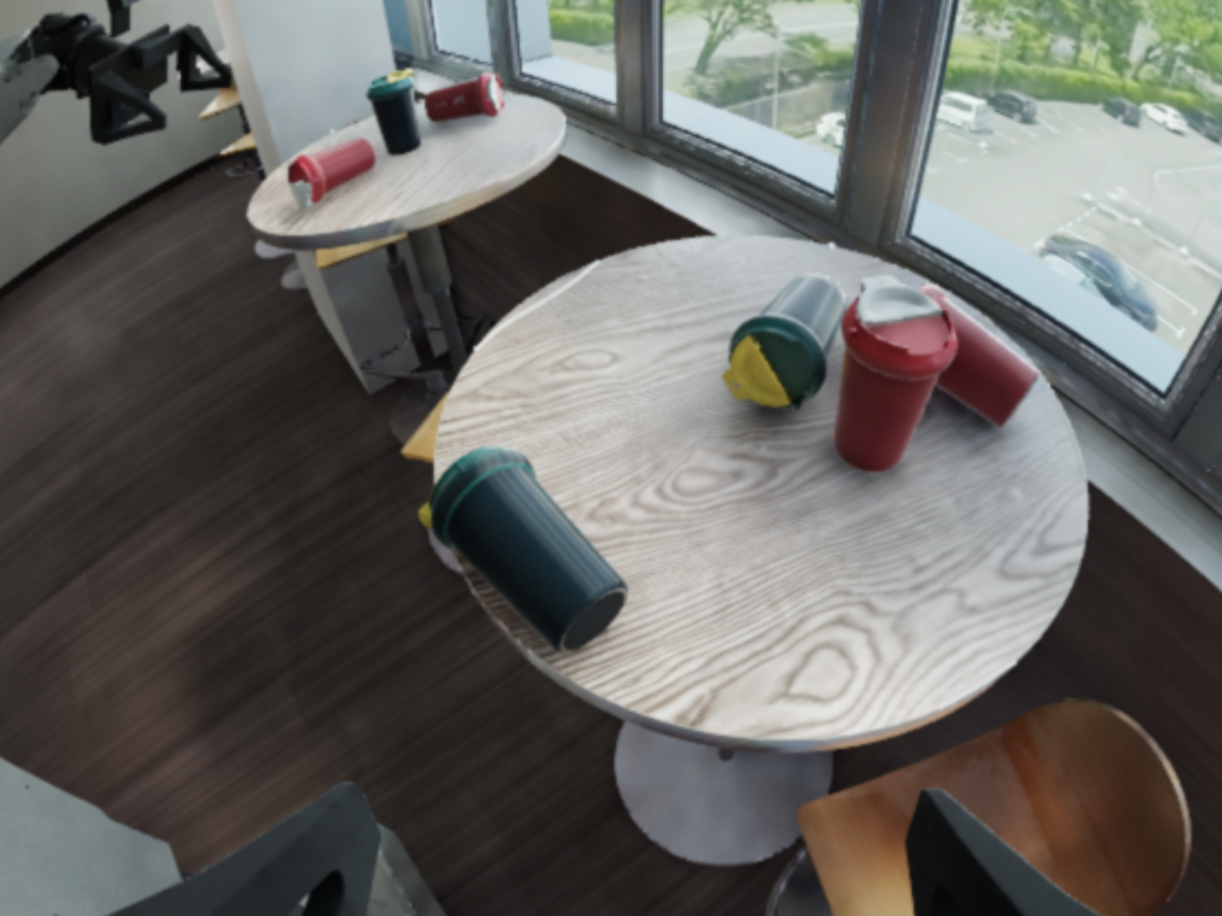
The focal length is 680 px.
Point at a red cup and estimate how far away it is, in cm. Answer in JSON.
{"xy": [901, 357], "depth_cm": 43.7}
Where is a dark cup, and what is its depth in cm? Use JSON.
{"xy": [404, 135], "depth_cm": 97.5}
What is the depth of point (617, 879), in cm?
125.4
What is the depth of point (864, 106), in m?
0.771
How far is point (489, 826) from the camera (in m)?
1.314
